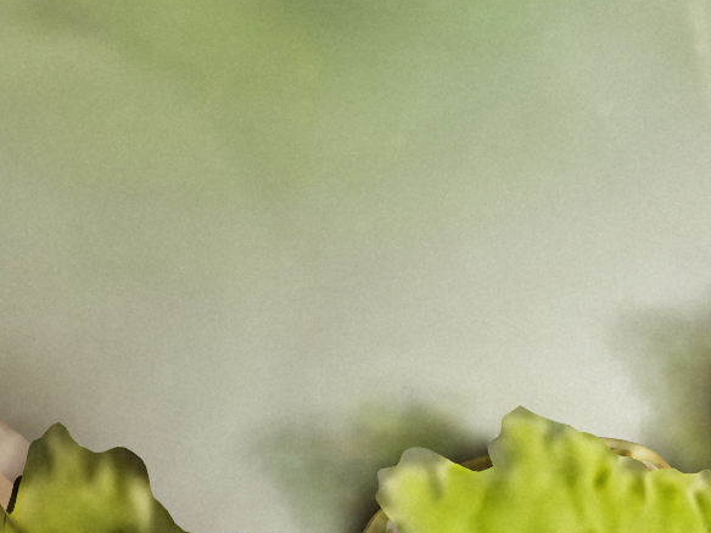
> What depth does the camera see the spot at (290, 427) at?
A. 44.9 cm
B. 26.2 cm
B
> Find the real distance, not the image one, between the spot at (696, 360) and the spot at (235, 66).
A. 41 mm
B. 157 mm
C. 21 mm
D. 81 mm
B
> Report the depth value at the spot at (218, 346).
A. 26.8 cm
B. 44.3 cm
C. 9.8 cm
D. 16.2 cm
A
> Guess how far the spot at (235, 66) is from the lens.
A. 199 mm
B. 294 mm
B
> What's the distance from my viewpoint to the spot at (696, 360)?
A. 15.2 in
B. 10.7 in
B
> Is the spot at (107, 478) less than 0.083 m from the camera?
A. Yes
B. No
B
